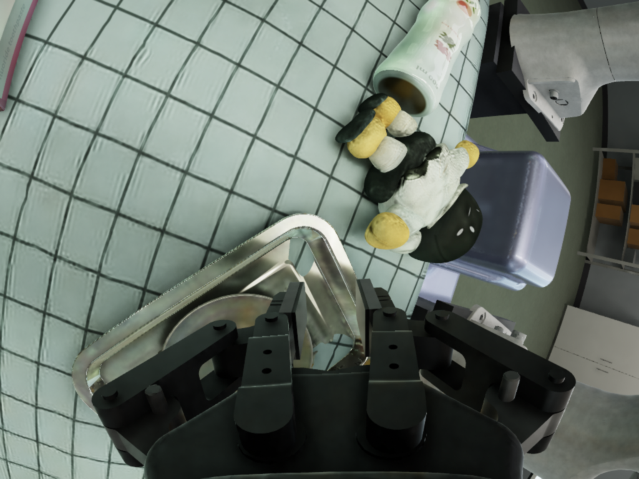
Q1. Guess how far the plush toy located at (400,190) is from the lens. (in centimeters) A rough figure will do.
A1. 25

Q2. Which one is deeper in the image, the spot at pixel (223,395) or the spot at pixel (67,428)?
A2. spot at pixel (67,428)

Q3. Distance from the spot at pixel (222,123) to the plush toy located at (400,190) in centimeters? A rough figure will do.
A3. 15

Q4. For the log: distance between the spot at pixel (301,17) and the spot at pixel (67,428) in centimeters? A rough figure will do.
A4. 41

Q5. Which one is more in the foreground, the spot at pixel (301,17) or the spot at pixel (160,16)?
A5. spot at pixel (160,16)

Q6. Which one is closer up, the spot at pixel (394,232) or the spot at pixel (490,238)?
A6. spot at pixel (394,232)

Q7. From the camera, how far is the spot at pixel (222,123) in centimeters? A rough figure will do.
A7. 22

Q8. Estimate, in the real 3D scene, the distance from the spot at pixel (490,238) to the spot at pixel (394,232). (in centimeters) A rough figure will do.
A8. 32

